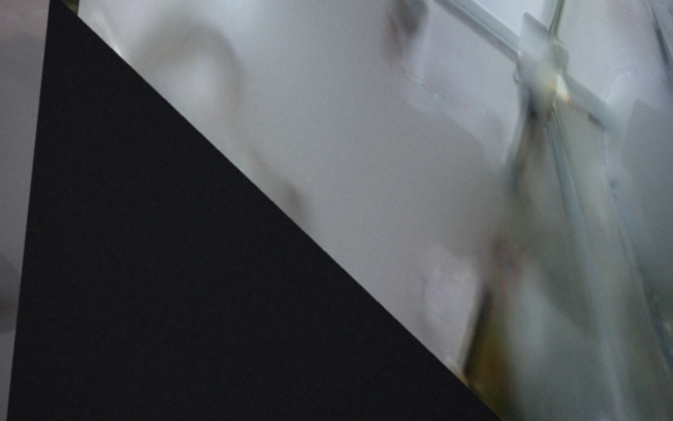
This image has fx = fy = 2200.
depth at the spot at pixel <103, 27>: 7 ft
